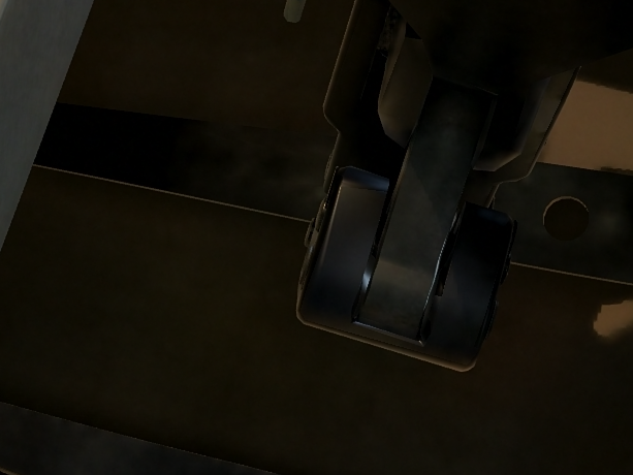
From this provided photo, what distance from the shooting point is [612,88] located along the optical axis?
49.7 centimetres

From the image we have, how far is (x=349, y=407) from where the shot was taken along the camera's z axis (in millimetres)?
463

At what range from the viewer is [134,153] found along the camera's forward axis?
1.492 feet

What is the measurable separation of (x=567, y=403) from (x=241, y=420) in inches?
2.48

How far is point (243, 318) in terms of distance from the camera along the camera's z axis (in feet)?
1.547

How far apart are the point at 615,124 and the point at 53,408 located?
0.423 ft

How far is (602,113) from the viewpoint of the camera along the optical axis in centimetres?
49.4

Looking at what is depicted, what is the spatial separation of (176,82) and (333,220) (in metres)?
0.159

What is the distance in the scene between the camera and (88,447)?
44.4cm

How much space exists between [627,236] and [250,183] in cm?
7.1

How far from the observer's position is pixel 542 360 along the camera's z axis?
468 millimetres

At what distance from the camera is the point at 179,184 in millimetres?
452

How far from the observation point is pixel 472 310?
0.341 meters

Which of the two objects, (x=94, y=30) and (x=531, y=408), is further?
(x=94, y=30)

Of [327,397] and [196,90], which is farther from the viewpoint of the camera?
[196,90]

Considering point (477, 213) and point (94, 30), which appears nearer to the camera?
point (477, 213)

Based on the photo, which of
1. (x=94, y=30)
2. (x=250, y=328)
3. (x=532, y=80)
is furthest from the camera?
(x=94, y=30)

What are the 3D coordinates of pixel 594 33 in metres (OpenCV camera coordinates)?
(0.037, -0.027, 0.317)

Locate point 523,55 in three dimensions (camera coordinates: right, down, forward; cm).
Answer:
(2.8, -2.4, 32.3)

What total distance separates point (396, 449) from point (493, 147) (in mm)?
134

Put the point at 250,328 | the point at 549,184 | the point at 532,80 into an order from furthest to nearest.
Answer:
1. the point at 250,328
2. the point at 549,184
3. the point at 532,80

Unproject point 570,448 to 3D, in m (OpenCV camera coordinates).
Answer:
(0.049, 0.040, 0.460)

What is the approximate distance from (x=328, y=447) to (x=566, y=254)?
61 millimetres
